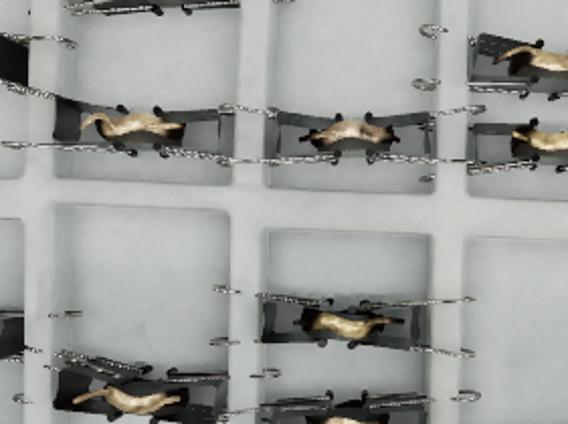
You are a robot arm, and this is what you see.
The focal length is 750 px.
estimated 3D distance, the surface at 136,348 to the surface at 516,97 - 245 mm
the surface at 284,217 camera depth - 383 mm
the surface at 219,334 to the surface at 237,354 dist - 30 mm
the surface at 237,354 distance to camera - 383 mm
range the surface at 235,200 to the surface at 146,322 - 87 mm
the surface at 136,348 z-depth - 415 mm
